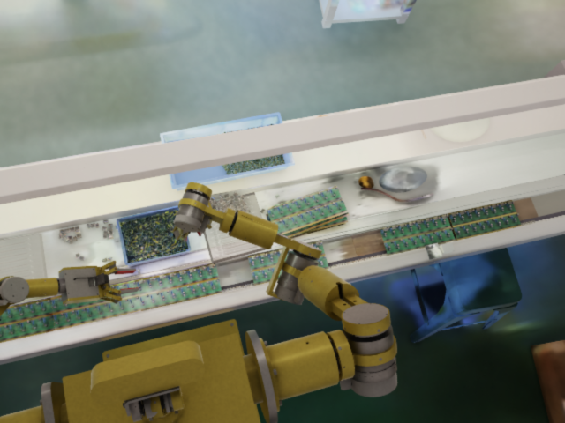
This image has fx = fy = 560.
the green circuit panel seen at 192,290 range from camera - 5.6 ft
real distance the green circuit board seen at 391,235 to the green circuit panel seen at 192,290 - 2.2 ft
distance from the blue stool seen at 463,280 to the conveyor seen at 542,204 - 1.3 ft
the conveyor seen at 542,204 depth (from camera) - 6.5 ft
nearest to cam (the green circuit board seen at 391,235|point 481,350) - the green circuit board seen at 391,235
